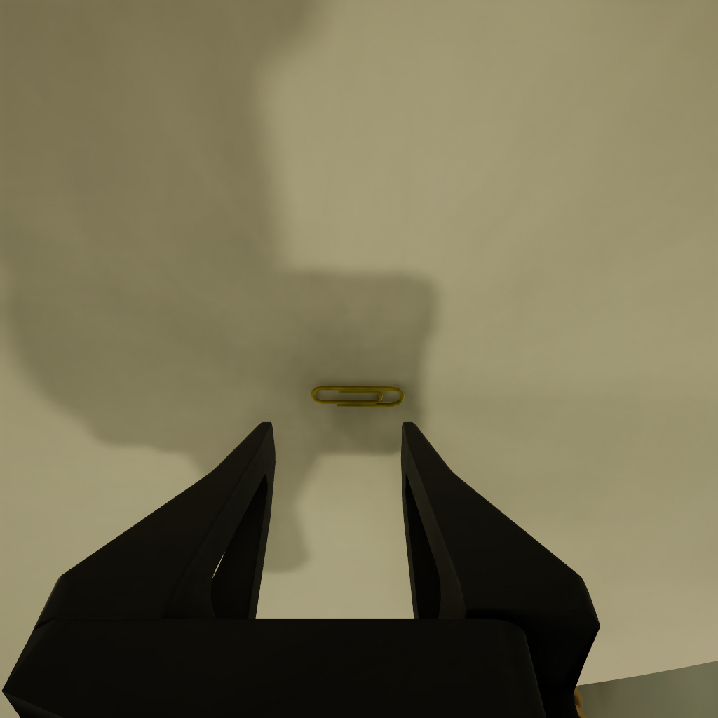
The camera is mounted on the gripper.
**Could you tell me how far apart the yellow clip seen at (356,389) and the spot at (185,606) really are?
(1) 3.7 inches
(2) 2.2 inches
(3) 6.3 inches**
1

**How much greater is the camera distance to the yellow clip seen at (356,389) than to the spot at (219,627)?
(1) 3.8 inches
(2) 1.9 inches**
1

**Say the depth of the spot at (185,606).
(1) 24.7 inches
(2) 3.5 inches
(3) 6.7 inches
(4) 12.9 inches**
2

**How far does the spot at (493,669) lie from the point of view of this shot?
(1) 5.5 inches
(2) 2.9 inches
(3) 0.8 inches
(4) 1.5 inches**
2

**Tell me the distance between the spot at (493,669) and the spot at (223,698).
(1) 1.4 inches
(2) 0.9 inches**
1

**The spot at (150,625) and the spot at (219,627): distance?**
0.4 inches

